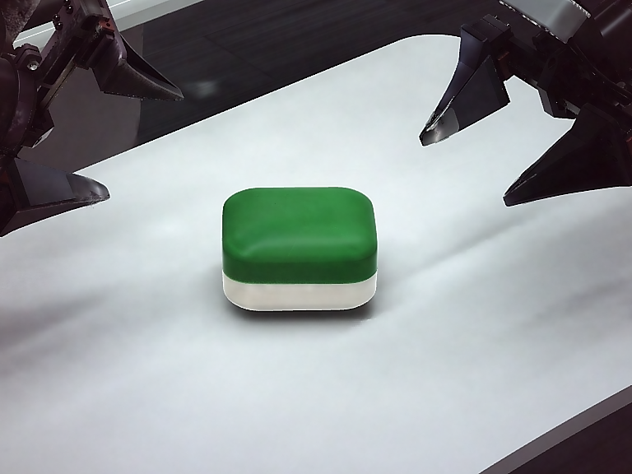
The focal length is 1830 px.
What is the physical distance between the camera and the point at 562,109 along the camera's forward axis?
1213mm

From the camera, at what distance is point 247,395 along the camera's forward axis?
3.762 feet

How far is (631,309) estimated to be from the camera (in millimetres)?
1227

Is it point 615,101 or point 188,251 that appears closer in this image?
point 615,101

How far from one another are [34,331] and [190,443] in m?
0.157

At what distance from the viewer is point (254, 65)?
114.75 inches

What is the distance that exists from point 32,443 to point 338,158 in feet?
1.267

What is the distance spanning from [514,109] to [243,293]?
358 millimetres

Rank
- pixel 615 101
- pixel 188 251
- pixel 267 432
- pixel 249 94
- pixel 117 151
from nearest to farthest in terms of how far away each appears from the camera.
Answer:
pixel 267 432 < pixel 615 101 < pixel 188 251 < pixel 117 151 < pixel 249 94

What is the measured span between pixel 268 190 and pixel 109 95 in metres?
0.442

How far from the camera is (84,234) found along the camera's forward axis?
1.298m

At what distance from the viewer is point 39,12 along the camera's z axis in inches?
55.14

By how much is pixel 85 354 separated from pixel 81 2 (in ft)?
0.777

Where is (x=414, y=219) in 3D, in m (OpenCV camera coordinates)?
(0.071, -0.013, 1.319)

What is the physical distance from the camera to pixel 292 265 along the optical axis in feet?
3.886

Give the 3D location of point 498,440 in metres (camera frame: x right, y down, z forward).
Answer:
(0.111, 0.124, 1.112)

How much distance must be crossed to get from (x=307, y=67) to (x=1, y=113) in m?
1.850

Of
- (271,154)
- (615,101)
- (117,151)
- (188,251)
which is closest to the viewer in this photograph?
(615,101)

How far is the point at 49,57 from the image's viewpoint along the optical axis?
1.095 meters

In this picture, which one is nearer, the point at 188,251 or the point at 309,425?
the point at 309,425

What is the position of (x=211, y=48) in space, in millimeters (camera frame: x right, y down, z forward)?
(-170, -304, 2960)

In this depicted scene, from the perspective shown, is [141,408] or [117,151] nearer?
[141,408]

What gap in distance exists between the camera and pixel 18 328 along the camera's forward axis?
120.3 cm
